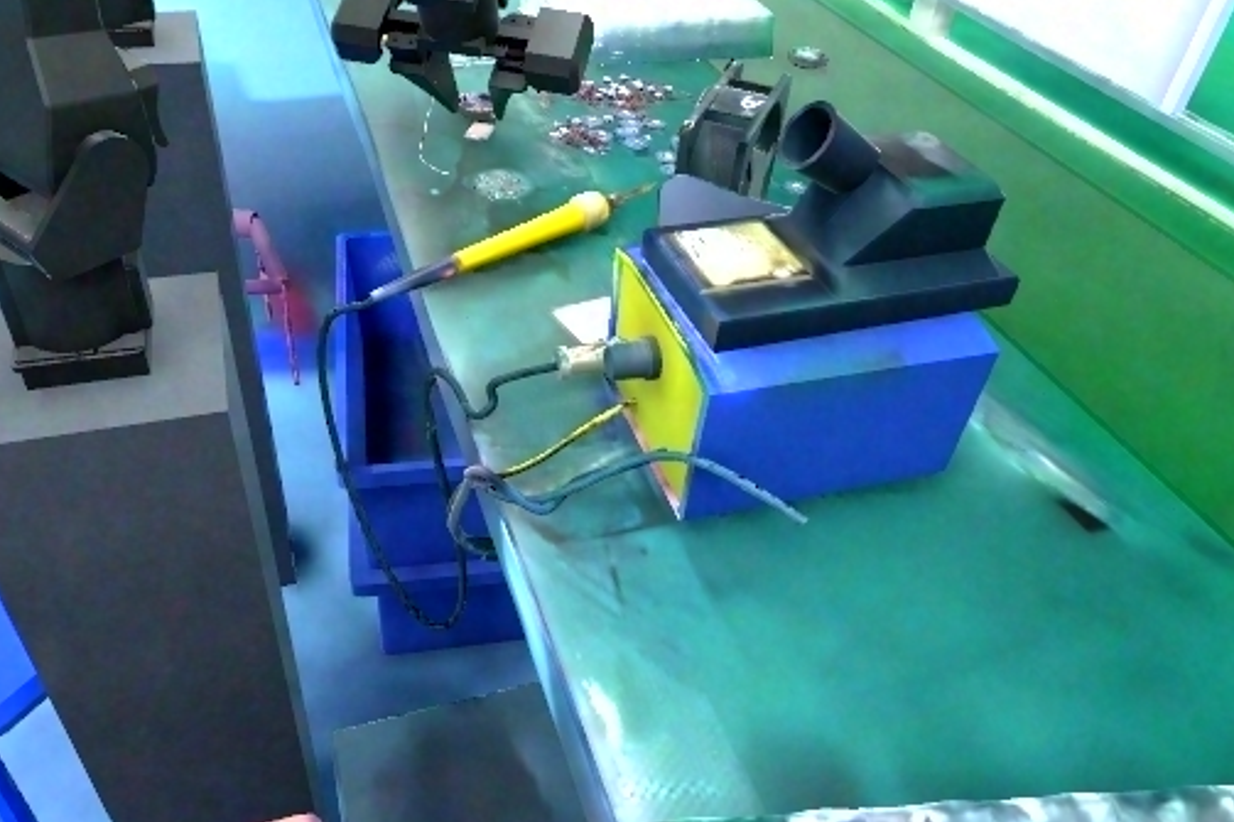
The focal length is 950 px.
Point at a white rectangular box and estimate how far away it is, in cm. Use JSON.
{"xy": [653, 15], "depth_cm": 93.5}
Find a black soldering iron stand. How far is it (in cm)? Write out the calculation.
Position in the image: (749, 283)
Endpoints: (640, 248), (1000, 188)
Size in the image = √((1000 − 640)² + (248 − 188)²) = 365 px
True size ≈ 16.7 cm
Depth = focal length × true size ÷ size in the image = 950 × 16.7 ÷ 365 = 43.5 cm
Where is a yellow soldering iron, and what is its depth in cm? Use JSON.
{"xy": [587, 217], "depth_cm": 65.9}
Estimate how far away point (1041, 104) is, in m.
0.937
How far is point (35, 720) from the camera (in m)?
1.148
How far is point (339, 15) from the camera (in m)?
0.688
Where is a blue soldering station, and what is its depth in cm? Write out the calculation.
Position in the image: (874, 393)
Endpoints: (579, 346), (966, 424)
Size in the image = √((966 − 579)² + (424 − 346)²) = 395 px
True size ≈ 20.1 cm
Depth = focal length × true size ÷ size in the image = 950 × 20.1 ÷ 395 = 48.3 cm
